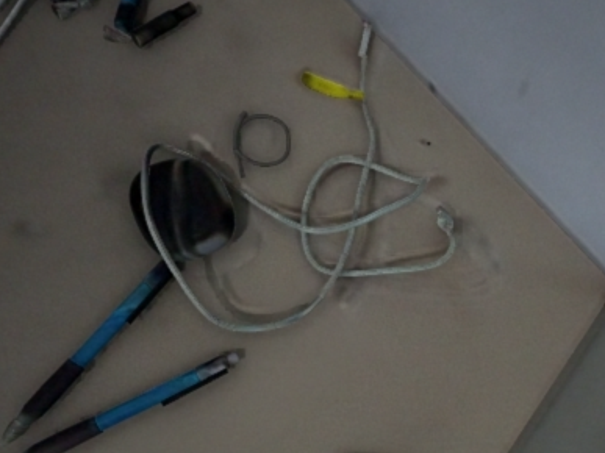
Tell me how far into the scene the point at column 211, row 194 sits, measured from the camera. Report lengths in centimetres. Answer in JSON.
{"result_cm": 30.8}
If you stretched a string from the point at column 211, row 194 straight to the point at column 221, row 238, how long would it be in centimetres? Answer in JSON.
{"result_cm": 2.8}
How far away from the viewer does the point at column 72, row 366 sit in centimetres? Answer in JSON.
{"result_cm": 27.3}
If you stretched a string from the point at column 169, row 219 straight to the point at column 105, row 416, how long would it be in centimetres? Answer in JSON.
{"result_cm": 12.1}
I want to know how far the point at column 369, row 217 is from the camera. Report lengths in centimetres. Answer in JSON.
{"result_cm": 28.1}
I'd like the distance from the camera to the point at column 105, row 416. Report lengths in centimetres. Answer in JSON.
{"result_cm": 26.7}
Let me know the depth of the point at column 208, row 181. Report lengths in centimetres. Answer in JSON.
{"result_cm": 31.1}
